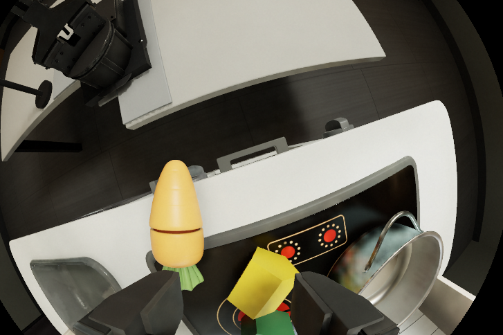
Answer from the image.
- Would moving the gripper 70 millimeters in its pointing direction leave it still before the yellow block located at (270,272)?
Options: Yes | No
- No
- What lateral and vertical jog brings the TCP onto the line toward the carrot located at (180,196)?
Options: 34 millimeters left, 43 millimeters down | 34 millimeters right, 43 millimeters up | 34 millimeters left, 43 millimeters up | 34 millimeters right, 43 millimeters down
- 34 millimeters left, 43 millimeters up
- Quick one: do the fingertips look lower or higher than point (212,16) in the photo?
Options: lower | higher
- lower
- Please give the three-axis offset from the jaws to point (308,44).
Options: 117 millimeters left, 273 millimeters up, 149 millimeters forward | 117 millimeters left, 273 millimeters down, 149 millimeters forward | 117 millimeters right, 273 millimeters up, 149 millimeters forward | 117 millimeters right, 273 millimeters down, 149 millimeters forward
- 117 millimeters right, 273 millimeters up, 149 millimeters forward
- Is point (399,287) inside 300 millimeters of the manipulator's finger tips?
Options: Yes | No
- Yes
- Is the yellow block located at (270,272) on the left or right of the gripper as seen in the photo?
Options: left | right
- right
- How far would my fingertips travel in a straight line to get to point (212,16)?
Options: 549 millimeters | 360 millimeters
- 360 millimeters
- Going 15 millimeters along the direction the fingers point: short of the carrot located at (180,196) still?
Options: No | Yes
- Yes
